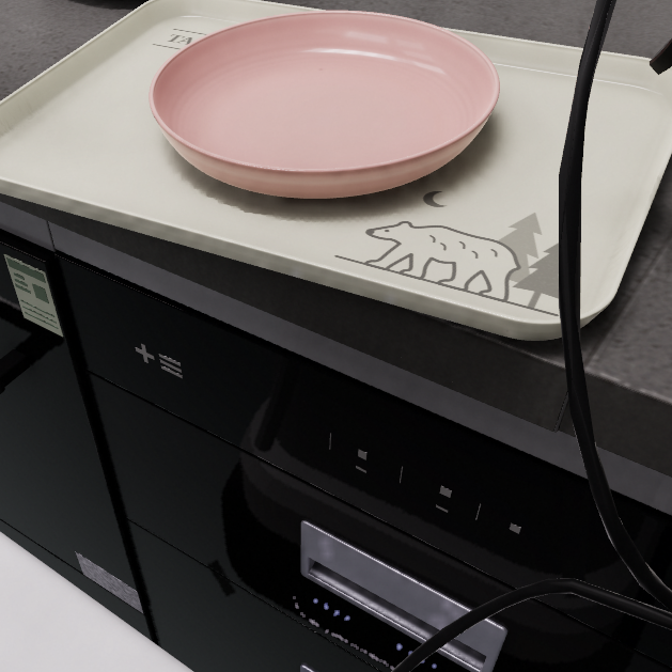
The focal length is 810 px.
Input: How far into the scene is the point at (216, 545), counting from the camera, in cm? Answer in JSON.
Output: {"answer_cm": 70.5}
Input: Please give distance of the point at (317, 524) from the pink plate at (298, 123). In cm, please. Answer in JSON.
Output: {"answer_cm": 27.7}
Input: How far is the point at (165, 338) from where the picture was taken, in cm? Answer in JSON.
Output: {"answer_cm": 56.0}
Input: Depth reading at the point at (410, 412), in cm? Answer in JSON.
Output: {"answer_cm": 47.0}
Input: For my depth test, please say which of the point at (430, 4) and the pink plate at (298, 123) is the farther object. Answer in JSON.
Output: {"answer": "point at (430, 4)"}
